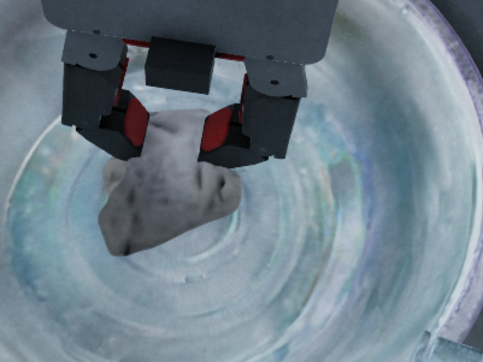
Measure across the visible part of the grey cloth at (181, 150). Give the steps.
Physical size ≈ 3.1 cm
Opposite edges: (160, 150), (199, 150)
Apparent size = 199 - 160 = 39 px
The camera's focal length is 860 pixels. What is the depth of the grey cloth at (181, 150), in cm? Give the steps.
Depth = focal length × physical size / apparent size = 860 × 3.1 / 39 = 68.4 cm
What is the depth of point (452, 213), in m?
0.647
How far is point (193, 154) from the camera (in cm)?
67.6
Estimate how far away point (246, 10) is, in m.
0.498
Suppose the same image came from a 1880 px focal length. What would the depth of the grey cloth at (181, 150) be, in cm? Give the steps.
Depth = focal length × physical size / apparent size = 1880 × 3.1 / 39 = 149.4 cm
